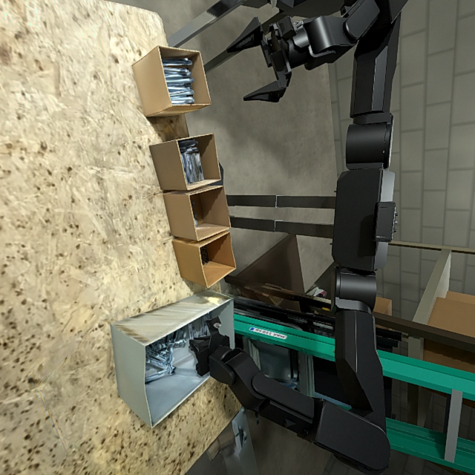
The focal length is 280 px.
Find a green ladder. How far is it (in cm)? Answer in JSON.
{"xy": [430, 450], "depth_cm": 126.5}
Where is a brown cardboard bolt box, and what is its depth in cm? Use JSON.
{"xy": [153, 84], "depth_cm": 58.3}
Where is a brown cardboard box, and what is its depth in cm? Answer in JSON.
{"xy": [176, 178], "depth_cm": 63.1}
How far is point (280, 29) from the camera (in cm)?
48.4
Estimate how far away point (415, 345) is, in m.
1.367
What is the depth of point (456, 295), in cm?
192.7
